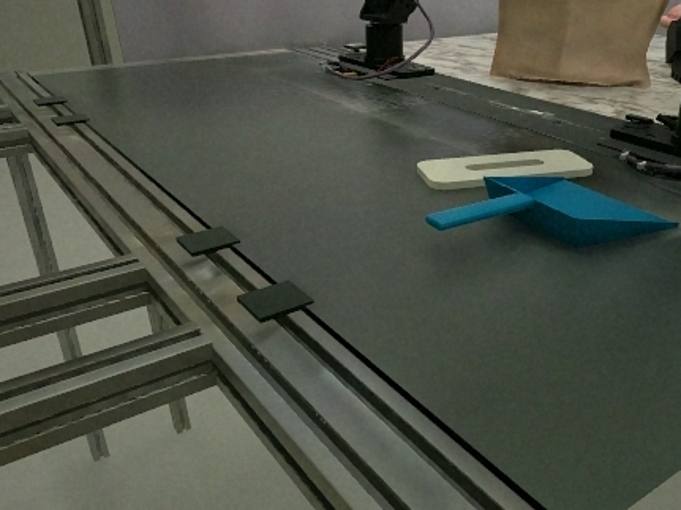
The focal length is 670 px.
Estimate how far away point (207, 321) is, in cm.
39.8
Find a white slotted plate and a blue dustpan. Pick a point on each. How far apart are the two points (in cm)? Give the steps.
White slotted plate: pixel (468, 176), depth ≈ 61.2 cm
Blue dustpan: pixel (563, 198), depth ≈ 57.7 cm
Gap in the image plane ≈ 8.4 cm
Depth gap = 61.2 - 57.7 = 3.5 cm
Distance = sqrt(gap in the image plane^2 + depth gap^2) = sqrt(8.4^2 + 3.5^2) = 9.1 cm
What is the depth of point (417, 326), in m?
0.392
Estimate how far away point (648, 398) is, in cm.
33.3
